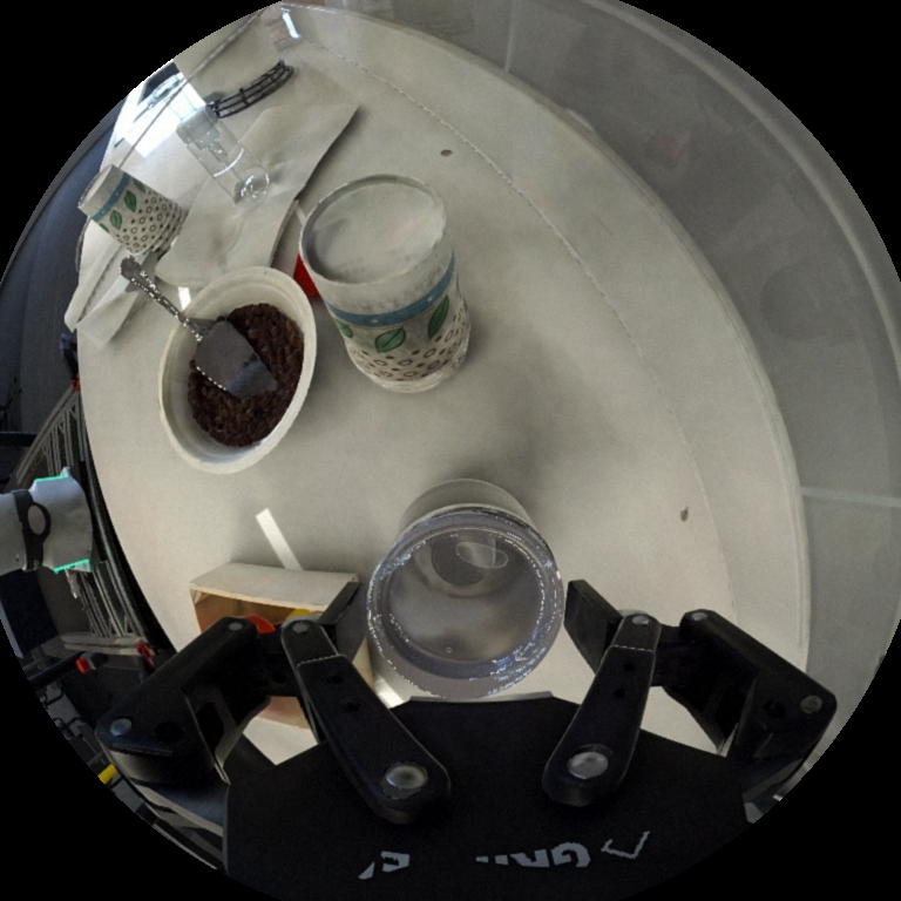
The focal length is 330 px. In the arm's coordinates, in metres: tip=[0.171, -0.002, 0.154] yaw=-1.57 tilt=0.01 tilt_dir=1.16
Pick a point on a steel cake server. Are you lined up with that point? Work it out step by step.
Steel cake server: at (232, 366)
Going straight down, the gripper lands at: (462, 555)
Gap right in the picture: about -0.181 m
Gap up in the picture: about 0.128 m
Picture right, in the arm's axes = (cos(yaw), sin(yaw)) = (cos(-1.57), sin(-1.57)) = (0.001, -1.000)
Picture up, in the arm's axes = (-sin(yaw), cos(yaw)) = (1.000, 0.001)
Move = gap right * picture right + gap up * picture up = -0.181 * (0.001, -1.000) + 0.128 * (1.000, 0.001) = (0.128, 0.181) m
Goal = tip + move = (0.171, -0.002) + (0.128, 0.181) = (0.299, 0.179) m
Distance to move = sqrt(0.128^2 + 0.181^2) = 0.222 m
Lined up (within 0.02 m)? 0.222 >= 0.02, so no
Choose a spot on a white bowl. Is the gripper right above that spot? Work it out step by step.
White bowl: at (282, 295)
Going straight down, the gripper lands at: (462, 555)
Gap right in the picture: about -0.131 m
Gap up in the picture: about 0.175 m
Picture right, in the arm's axes = (cos(yaw), sin(yaw)) = (cos(-1.57), sin(-1.57)) = (0.001, -1.000)
Picture up, in the arm's axes = (-sin(yaw), cos(yaw)) = (1.000, 0.001)
Move = gap right * picture right + gap up * picture up = -0.131 * (0.001, -1.000) + 0.175 * (1.000, 0.001) = (0.175, 0.131) m
Goal = tip + move = (0.171, -0.002) + (0.175, 0.131) = (0.346, 0.129) m
Distance to move = sqrt(0.175^2 + 0.131^2) = 0.219 m
Lined up (within 0.02 m)? 0.219 >= 0.02, so no
